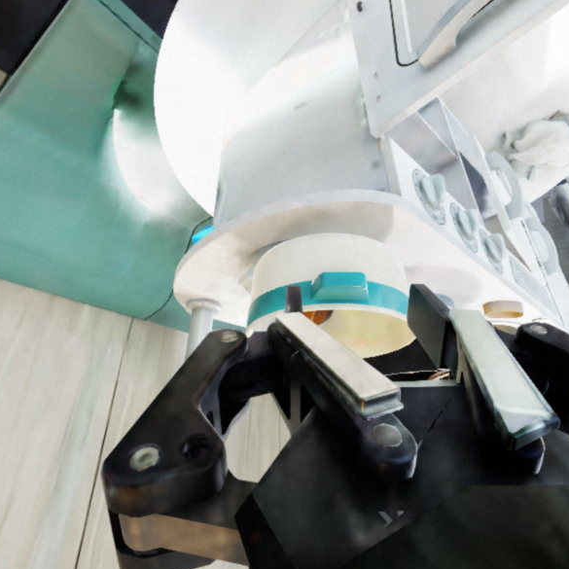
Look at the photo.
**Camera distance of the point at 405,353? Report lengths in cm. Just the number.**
35.8

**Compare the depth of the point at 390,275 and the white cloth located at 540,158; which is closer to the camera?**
point at 390,275

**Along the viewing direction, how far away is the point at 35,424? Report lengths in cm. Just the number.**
124.0

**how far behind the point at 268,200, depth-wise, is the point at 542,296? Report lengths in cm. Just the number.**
10.9

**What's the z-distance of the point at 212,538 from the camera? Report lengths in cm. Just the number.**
7.5

